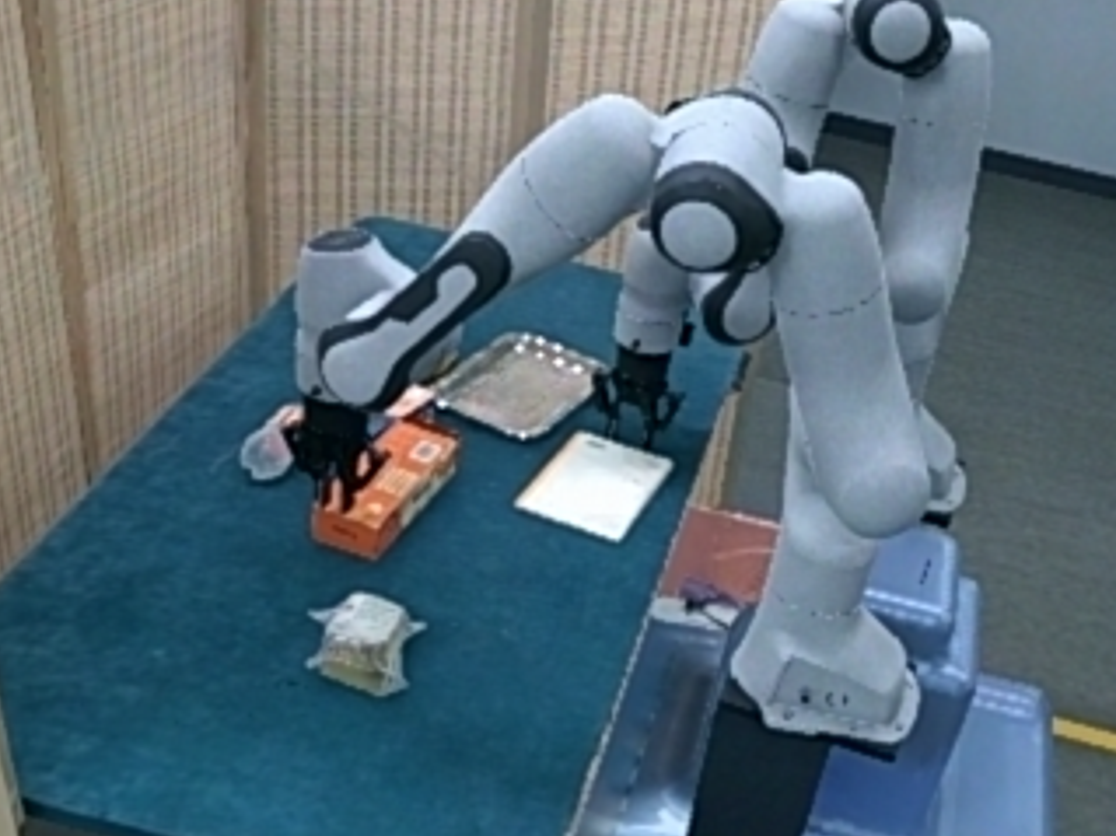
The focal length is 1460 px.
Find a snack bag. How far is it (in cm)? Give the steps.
Location: (351, 638)
Endpoints: (346, 685), (375, 598)
Apparent span = √((375 - 346)² + (685 - 598)²) = 92 px
Real span ≈ 10.4 cm
Depth = focal length × real span / apparent span = 1460 × 10.4 / 92 = 165.0 cm
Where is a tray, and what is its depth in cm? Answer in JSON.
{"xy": [509, 390], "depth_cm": 214.3}
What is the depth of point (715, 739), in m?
1.725
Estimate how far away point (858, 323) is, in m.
1.376
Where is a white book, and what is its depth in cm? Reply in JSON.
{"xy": [571, 494], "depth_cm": 195.3}
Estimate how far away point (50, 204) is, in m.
2.136
